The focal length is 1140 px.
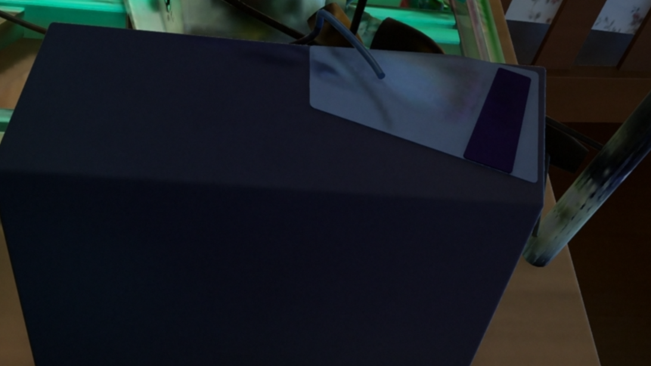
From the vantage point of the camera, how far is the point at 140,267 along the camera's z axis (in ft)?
2.113

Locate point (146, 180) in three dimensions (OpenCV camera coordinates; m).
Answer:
(-0.093, -0.001, 0.593)

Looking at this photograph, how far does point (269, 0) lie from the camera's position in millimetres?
824

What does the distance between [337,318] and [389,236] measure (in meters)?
0.083

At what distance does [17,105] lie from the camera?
603mm

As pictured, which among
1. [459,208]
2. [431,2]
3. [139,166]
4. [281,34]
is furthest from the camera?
[431,2]

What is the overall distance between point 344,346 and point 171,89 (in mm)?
209

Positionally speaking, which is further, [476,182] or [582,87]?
[582,87]

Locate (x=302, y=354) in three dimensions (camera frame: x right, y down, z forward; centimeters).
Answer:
(-1.5, 11.0, 73.0)

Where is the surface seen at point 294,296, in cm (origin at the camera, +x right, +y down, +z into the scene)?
(-1.8, 6.8, 68.3)

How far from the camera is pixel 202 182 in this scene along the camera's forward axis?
600 millimetres

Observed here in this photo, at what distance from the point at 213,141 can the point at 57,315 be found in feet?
0.478

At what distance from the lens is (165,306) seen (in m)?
0.673

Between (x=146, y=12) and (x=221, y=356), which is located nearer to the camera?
(x=221, y=356)

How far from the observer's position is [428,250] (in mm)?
663

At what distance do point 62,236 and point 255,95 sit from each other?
13.3 cm

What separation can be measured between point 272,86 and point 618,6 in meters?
0.781

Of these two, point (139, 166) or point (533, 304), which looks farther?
point (533, 304)

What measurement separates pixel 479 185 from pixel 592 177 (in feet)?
0.676

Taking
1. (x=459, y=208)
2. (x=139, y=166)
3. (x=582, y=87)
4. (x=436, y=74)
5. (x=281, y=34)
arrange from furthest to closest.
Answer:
(x=582, y=87), (x=281, y=34), (x=436, y=74), (x=459, y=208), (x=139, y=166)

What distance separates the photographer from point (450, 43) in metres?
0.991

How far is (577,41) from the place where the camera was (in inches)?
52.94

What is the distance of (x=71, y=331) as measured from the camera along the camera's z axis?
676 millimetres
